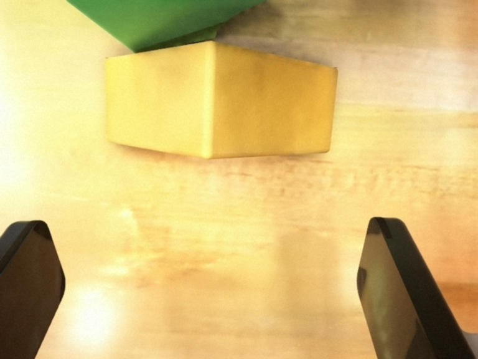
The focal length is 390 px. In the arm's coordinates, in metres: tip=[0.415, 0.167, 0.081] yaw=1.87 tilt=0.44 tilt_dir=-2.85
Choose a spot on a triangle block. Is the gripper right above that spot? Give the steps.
Triangle block: at (248, 103)
Spot straight below the gripper: (223, 183)
Error right in the image ≈ 0.010 m
Error up in the image ≈ 0.033 m
Image right, in the arm's axes = (cos(yaw), sin(yaw)) = (cos(1.87), sin(1.87)) = (-0.295, 0.956)
Image up, in the arm's axes = (-sin(yaw), cos(yaw)) = (-0.956, -0.295)
Move = error right × image right + error up × image up = 0.010 × (-0.295, 0.956) + 0.033 × (-0.956, -0.295) = (-0.034, 0.000) m
New position = tip + move = (0.415, 0.167) + (-0.034, 0.000) = (0.381, 0.167) m
Length of the move = √((-0.034)² + 0.000²) = 0.034 m
Lined up (within 0.02 m)? 0.034 ≥ 0.02, so no
